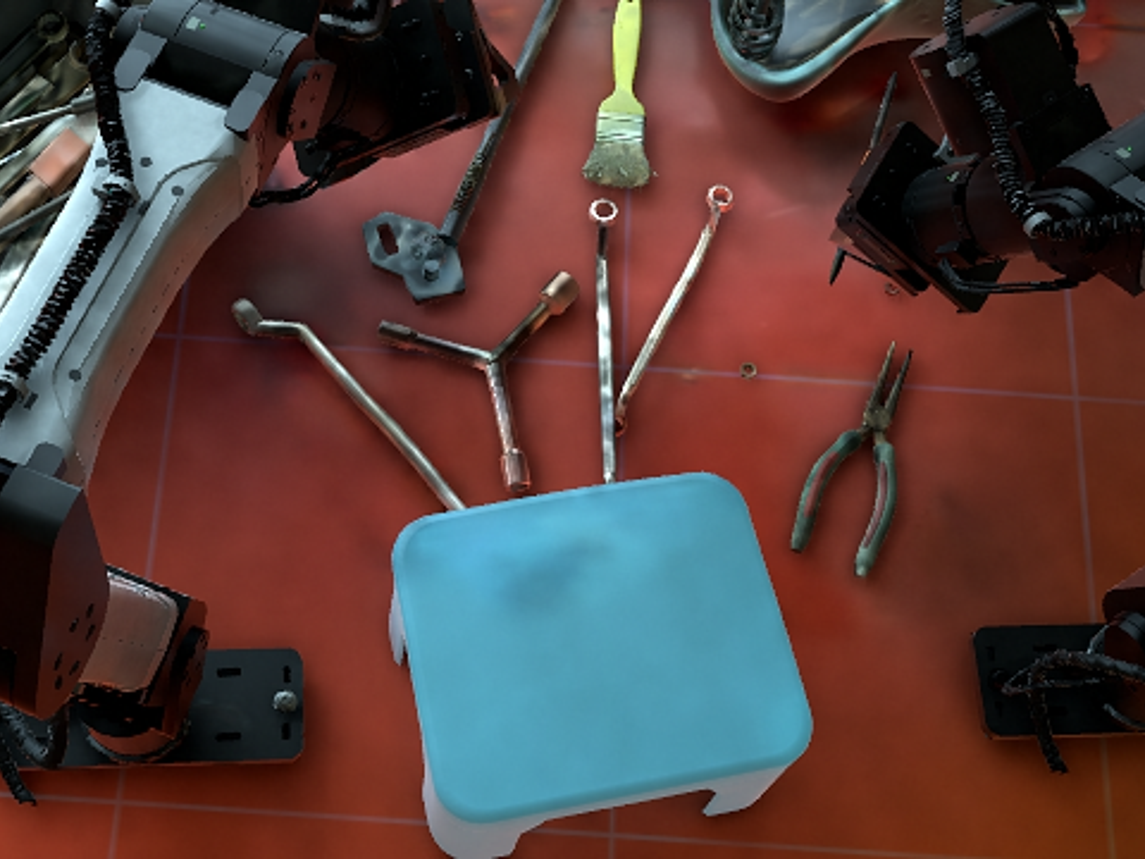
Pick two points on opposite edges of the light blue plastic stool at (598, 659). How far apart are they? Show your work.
True size: about 21.1 cm
Opposite edges: (415, 695), (784, 623)
Size in the image = sqrt((784 - 415)^2 + (695 - 623)^2) = 376 px
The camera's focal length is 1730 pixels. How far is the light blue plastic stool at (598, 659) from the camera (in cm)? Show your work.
Depth = focal length * true size / size in the image = 1730 * 21.1 / 376 = 97.1 cm
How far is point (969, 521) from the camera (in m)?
1.144
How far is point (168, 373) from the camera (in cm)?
116.6
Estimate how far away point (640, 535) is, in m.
0.989
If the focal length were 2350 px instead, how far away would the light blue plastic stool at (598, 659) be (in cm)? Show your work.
Depth = focal length * true size / size in the image = 2350 * 21.1 / 376 = 131.9 cm
